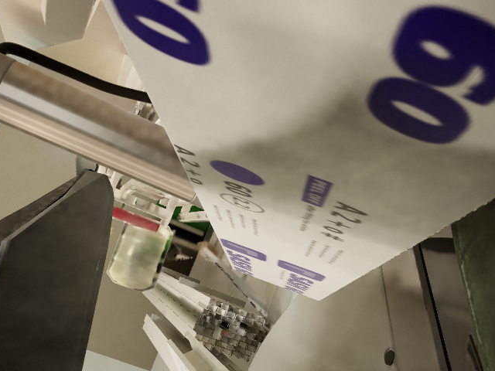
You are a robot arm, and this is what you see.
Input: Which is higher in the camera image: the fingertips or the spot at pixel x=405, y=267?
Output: the fingertips
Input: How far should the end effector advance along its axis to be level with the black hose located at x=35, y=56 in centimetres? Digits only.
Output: 15.3
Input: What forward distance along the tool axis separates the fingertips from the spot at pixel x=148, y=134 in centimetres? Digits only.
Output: 10.8
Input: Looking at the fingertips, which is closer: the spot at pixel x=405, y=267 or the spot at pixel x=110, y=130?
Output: spot at pixel x=110, y=130
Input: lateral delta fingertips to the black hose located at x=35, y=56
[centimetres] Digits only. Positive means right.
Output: -12.7
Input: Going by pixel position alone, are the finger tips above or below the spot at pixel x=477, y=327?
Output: above
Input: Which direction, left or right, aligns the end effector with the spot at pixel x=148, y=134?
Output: left
